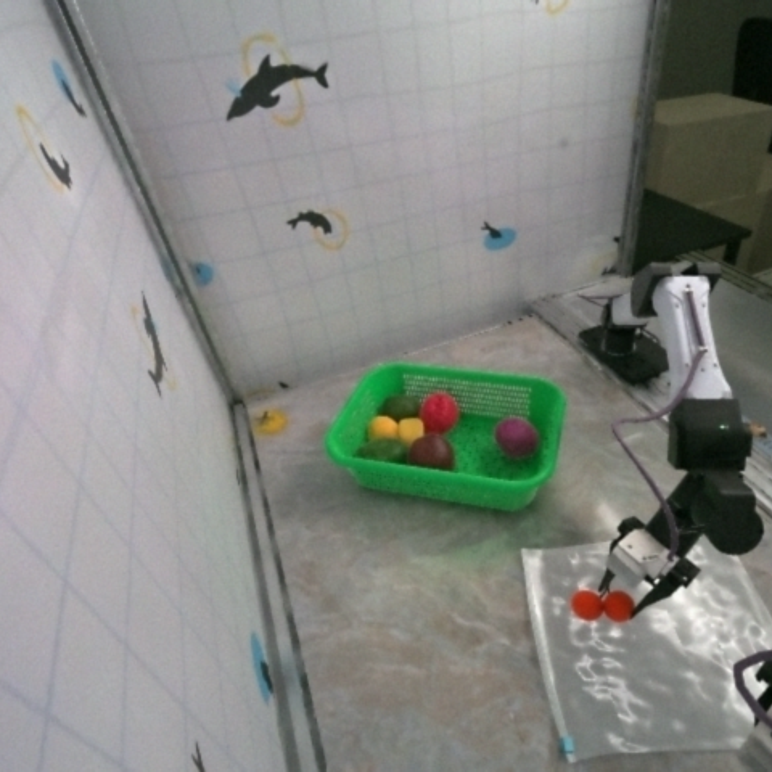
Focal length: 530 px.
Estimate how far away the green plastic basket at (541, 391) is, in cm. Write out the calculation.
True span ≈ 37.3 cm
Edges: (339, 413), (557, 449)
Span in pixels = √((557 − 339)² + (449 − 413)²) = 221 px
Depth = focal length × true span ÷ span in pixels = 530 × 37.3 ÷ 221 = 89.5 cm
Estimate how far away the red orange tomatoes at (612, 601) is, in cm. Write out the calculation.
True span ≈ 7.8 cm
Edges: (571, 600), (635, 603)
Span in pixels = √((635 − 571)² + (603 − 600)²) = 64 px
Depth = focal length × true span ÷ span in pixels = 530 × 7.8 ÷ 64 = 64.6 cm
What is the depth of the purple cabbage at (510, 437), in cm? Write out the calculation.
True span ≈ 7.5 cm
Edges: (494, 437), (538, 437)
Span in pixels = 538 − 494 = 44 px
Depth = focal length × true span ÷ span in pixels = 530 × 7.5 ÷ 44 = 90.3 cm
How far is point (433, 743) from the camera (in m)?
0.600
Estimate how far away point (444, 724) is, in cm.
61.5
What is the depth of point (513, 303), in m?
1.360
